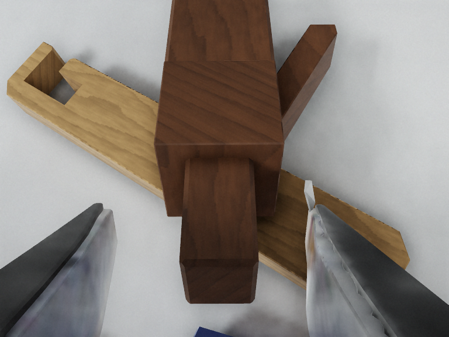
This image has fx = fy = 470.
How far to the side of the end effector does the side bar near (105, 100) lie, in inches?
left by 1.3 inches
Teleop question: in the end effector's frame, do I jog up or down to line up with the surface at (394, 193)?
down
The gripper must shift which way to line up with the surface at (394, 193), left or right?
right
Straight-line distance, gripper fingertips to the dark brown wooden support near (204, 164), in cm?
1.6 centimetres
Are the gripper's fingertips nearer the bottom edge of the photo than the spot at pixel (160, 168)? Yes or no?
yes
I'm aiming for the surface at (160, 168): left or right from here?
left
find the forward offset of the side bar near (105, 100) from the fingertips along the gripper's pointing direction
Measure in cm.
6.6 centimetres
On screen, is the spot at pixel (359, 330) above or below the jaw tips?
below
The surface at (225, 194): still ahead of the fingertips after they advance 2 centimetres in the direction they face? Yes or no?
no
